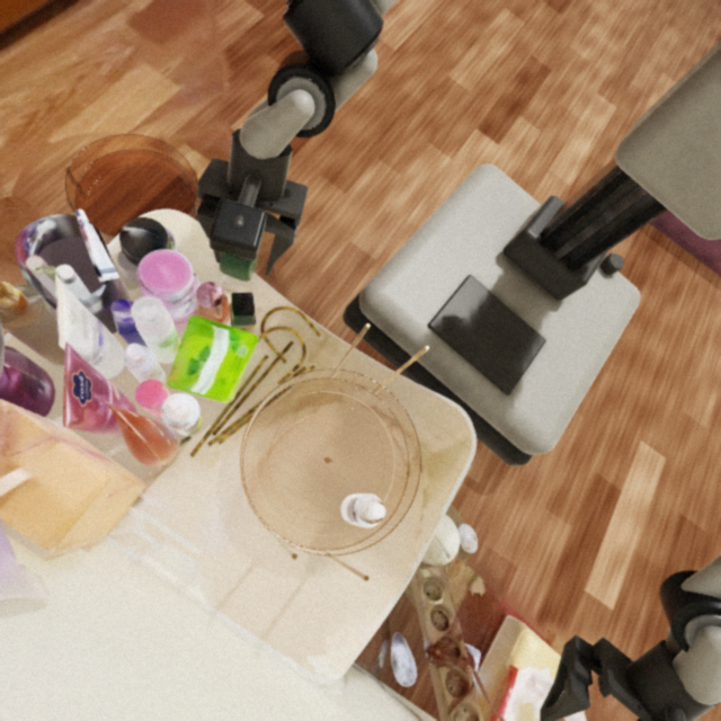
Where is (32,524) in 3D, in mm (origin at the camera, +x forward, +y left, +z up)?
(410, 288, -144)

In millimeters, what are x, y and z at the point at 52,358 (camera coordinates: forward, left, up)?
(589, 388, 2)

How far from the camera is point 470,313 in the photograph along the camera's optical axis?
34.89 inches

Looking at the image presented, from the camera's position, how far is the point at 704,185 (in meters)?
0.52

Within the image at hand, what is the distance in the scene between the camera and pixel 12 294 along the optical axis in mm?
445

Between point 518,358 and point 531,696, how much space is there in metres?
0.58

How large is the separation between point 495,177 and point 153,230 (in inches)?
28.12

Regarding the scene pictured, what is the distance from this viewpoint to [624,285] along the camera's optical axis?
1.01 meters

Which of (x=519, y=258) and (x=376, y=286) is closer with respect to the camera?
(x=376, y=286)

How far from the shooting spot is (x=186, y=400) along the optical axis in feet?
1.72

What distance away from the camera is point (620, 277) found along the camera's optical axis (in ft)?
3.32

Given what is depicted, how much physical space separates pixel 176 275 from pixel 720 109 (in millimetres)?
611

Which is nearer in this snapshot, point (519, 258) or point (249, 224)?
point (249, 224)

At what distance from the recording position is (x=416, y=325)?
0.86m

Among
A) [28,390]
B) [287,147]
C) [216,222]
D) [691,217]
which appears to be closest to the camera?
[216,222]

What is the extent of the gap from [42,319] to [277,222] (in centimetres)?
27.7

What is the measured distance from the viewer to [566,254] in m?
0.87
